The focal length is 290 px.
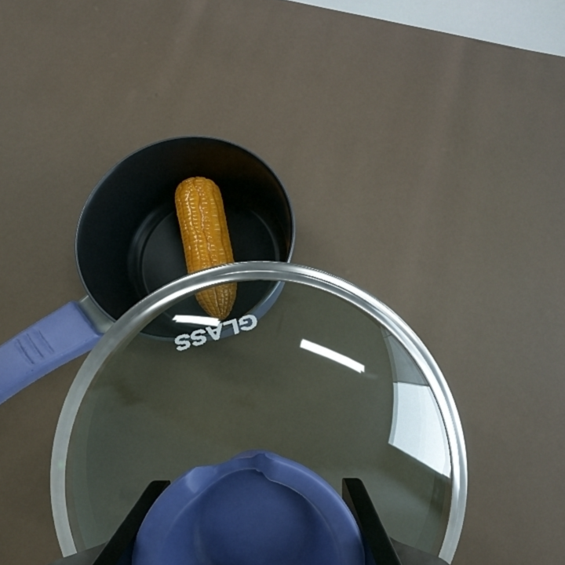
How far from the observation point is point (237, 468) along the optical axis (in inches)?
3.28

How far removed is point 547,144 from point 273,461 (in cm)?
44.4

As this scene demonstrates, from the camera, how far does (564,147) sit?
0.330 metres

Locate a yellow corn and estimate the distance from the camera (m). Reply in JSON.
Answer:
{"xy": [198, 231], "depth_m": 0.260}

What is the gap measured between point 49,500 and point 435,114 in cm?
55.0

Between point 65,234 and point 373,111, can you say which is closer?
point 65,234

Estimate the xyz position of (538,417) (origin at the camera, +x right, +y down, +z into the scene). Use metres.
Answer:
(0.229, 0.120, 0.263)

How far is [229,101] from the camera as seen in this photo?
34.8 cm

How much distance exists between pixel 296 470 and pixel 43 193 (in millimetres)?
395

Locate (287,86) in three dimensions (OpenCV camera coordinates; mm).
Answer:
(6, -240, 353)

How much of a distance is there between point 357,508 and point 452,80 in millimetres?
450

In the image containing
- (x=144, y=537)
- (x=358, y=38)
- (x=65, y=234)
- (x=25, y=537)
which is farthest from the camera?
(x=358, y=38)

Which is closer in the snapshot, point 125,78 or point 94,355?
point 94,355

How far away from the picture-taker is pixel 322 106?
34.6 centimetres

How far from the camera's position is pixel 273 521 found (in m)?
0.091

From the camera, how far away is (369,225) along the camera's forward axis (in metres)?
0.308

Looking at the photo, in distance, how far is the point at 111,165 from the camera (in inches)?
12.91

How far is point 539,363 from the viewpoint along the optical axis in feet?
0.899
